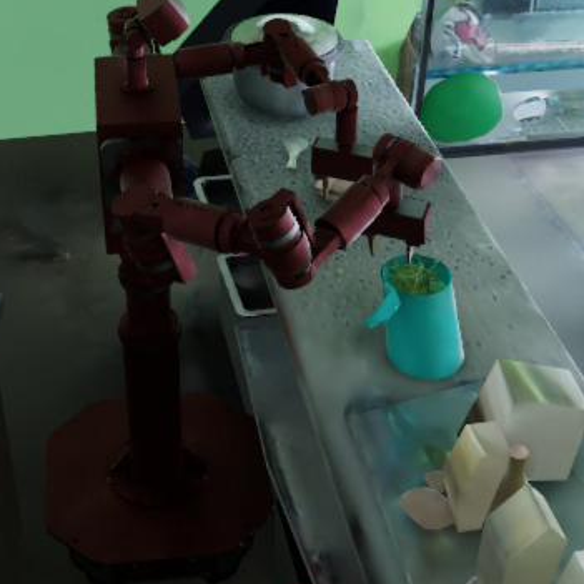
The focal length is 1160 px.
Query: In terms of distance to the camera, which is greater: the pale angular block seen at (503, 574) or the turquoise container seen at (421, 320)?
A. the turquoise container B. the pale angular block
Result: A
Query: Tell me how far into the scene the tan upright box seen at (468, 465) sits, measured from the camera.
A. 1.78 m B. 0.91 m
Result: A
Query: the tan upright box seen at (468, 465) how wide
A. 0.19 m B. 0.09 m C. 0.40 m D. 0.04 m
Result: B
